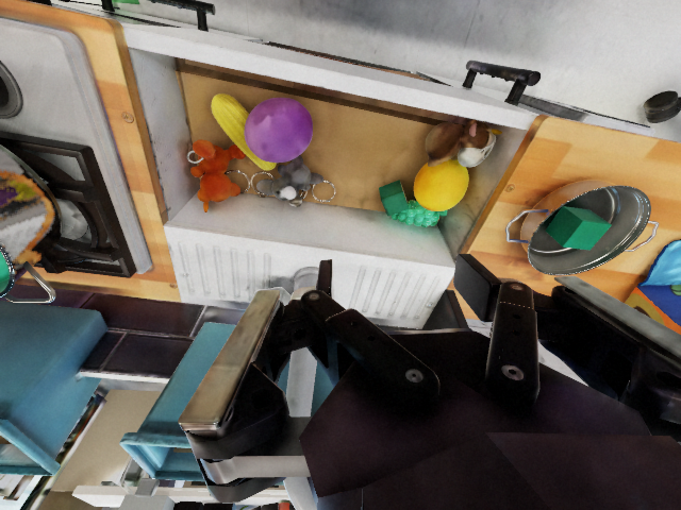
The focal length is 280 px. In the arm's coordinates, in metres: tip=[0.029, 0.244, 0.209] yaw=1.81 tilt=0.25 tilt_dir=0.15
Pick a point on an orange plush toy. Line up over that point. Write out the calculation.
Orange plush toy: pixel (215, 156)
Going straight down, the gripper lands at: (366, 154)
Offset right in the image ≈ -0.169 m
Offset up in the image ≈ 0.015 m
Image right, in the arm's axes = (cos(yaw), sin(yaw)) = (cos(1.81), sin(1.81)) = (-0.237, 0.972)
Image up, in the arm's axes = (-sin(yaw), cos(yaw)) = (-0.972, -0.237)
Move = offset right × image right + offset up × image up = -0.169 × (-0.237, 0.972) + 0.015 × (-0.972, -0.237) = (0.025, -0.168) m
Target = tip + move = (0.029, 0.244) + (0.025, -0.168) = (0.054, 0.076) m
Distance to move = √(0.025² + (-0.168)²) = 0.170 m
Lined up to begin with (within 0.02 m)? 0.170 ≥ 0.02, so no
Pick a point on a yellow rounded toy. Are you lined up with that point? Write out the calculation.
Yellow rounded toy: pixel (435, 186)
Going straight down, the gripper lands at: (366, 154)
Offset right in the image ≈ 0.069 m
Offset up in the image ≈ -0.019 m
Image right, in the arm's axes = (cos(yaw), sin(yaw)) = (cos(1.81), sin(1.81)) = (-0.237, 0.972)
Image up, in the arm's axes = (-sin(yaw), cos(yaw)) = (-0.972, -0.237)
Move = offset right × image right + offset up × image up = 0.069 × (-0.237, 0.972) + (-0.019) × (-0.972, -0.237) = (0.002, 0.072) m
Target = tip + move = (0.029, 0.244) + (0.002, 0.072) = (0.031, 0.316) m
Distance to move = √(0.002² + 0.072²) = 0.072 m
Lined up (within 0.02 m)? 0.072 ≥ 0.02, so no
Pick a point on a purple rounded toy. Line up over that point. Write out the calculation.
Purple rounded toy: pixel (269, 136)
Going straight down, the gripper lands at: (366, 154)
Offset right in the image ≈ -0.097 m
Offset up in the image ≈ 0.042 m
Image right, in the arm's axes = (cos(yaw), sin(yaw)) = (cos(1.81), sin(1.81)) = (-0.237, 0.972)
Image up, in the arm's axes = (-sin(yaw), cos(yaw)) = (-0.972, -0.237)
Move = offset right × image right + offset up × image up = -0.097 × (-0.237, 0.972) + 0.042 × (-0.972, -0.237) = (-0.018, -0.104) m
Target = tip + move = (0.029, 0.244) + (-0.018, -0.104) = (0.011, 0.140) m
Distance to move = √((-0.018)² + (-0.104)²) = 0.106 m
Lined up to begin with (within 0.02 m)? 0.106 ≥ 0.02, so no
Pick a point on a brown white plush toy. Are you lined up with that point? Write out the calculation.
Brown white plush toy: pixel (482, 136)
Going straight down, the gripper lands at: (366, 154)
Offset right in the image ≈ 0.106 m
Offset up in the image ≈ 0.031 m
Image right, in the arm's axes = (cos(yaw), sin(yaw)) = (cos(1.81), sin(1.81)) = (-0.237, 0.972)
Image up, in the arm's axes = (-sin(yaw), cos(yaw)) = (-0.972, -0.237)
Move = offset right × image right + offset up × image up = 0.106 × (-0.237, 0.972) + 0.031 × (-0.972, -0.237) = (-0.055, 0.096) m
Target = tip + move = (0.029, 0.244) + (-0.055, 0.096) = (-0.026, 0.340) m
Distance to move = √((-0.055)² + 0.096²) = 0.111 m
Lined up (within 0.02 m)? 0.111 ≥ 0.02, so no
